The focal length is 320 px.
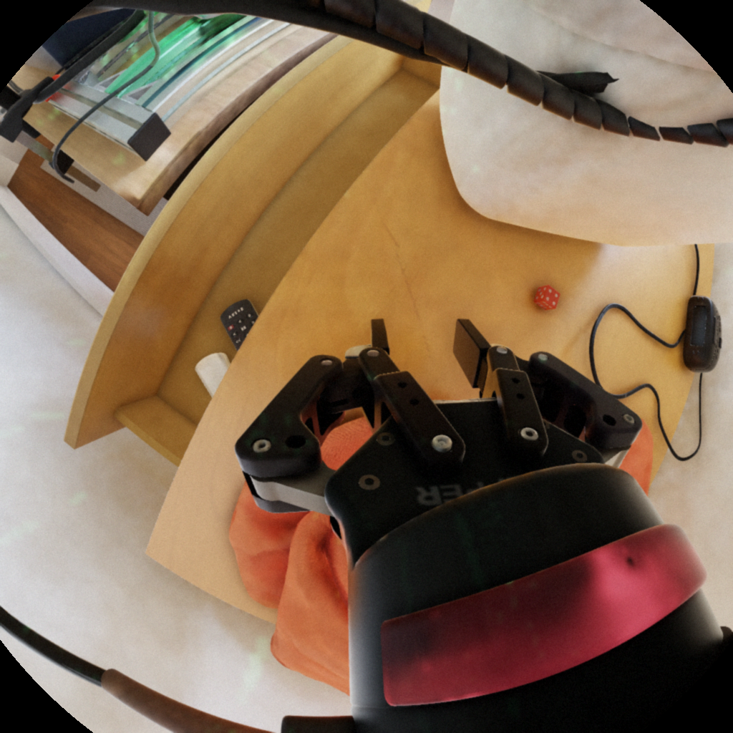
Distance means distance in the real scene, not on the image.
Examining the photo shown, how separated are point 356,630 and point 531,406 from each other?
0.078 m

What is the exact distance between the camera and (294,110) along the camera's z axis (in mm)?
274

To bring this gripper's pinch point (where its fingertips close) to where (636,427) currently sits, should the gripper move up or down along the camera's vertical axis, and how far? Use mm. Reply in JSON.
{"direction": "down", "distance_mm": 39}

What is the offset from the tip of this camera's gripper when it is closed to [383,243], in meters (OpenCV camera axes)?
(-0.017, -0.067, 0.034)

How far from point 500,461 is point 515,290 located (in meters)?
0.183

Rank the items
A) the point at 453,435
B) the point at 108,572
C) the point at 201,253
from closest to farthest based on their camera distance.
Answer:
the point at 453,435
the point at 108,572
the point at 201,253

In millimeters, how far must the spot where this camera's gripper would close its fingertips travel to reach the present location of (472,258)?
89

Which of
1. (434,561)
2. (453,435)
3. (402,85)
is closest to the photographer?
(434,561)

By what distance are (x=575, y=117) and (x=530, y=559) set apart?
0.359 feet

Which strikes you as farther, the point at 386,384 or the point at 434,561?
the point at 386,384

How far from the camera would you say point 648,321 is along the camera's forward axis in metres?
0.240

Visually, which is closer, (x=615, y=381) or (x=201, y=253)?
(x=615, y=381)

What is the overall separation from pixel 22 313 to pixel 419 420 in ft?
2.694

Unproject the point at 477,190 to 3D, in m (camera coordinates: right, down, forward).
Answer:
(0.068, -0.107, 0.163)

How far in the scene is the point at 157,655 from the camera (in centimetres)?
15.0

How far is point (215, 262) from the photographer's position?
1.196ft

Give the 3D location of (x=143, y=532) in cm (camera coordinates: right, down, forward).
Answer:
(-27.1, 20.1, 27.8)

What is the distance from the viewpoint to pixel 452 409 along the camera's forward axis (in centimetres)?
9.8

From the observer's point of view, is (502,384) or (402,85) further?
(402,85)

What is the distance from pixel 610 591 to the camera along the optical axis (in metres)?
0.022

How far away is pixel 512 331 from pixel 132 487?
487mm

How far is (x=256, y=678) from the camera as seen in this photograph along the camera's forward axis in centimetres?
18.8

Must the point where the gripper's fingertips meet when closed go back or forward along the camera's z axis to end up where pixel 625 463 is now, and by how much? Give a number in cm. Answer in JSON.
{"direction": "forward", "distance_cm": 4.2}

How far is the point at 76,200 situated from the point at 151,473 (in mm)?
1326

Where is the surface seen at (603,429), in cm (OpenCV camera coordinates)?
(7.8, 2.1, 8.2)

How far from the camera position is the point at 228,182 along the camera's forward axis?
27.3 centimetres

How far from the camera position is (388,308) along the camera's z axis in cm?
21.0
